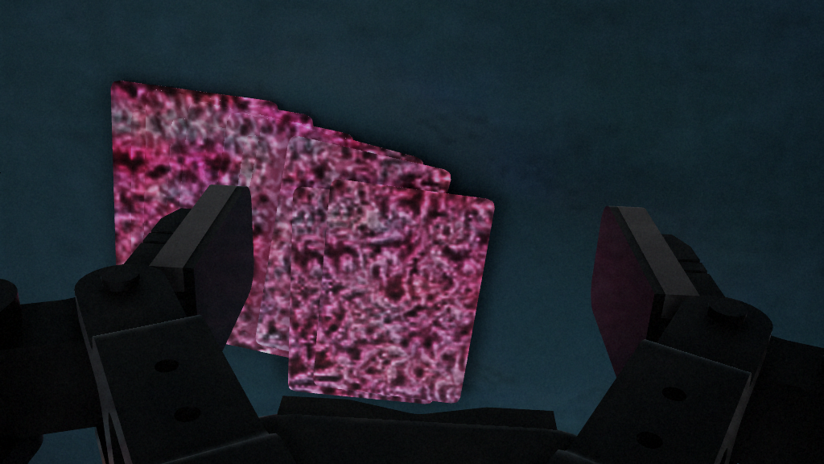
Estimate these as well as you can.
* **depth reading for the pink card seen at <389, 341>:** 0.300 m
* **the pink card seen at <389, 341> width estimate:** 0.057 m
